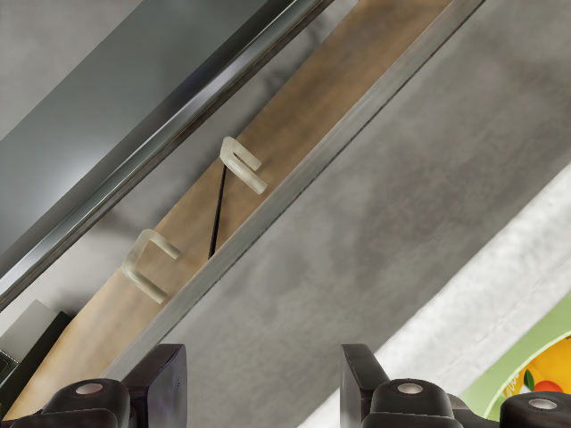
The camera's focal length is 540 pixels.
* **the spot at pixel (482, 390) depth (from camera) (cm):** 26
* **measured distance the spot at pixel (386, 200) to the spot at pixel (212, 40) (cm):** 8
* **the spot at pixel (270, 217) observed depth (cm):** 18
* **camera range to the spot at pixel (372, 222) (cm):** 17
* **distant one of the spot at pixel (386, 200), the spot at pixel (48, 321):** spot at pixel (48, 321)
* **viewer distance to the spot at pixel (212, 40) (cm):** 19
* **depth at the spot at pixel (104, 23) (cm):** 19
